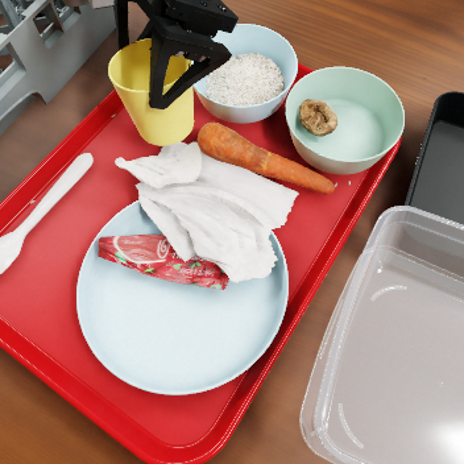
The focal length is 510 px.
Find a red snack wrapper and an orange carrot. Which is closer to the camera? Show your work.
Red snack wrapper: pixel (149, 261), depth ≈ 46.3 cm
Orange carrot: pixel (232, 143), depth ≈ 51.0 cm
Depths: 46.3 < 51.0
Closer: red snack wrapper
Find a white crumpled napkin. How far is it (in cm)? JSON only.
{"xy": [233, 220], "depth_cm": 47.0}
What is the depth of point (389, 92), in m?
0.527
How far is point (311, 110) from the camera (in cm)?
54.8
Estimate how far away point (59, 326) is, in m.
0.449
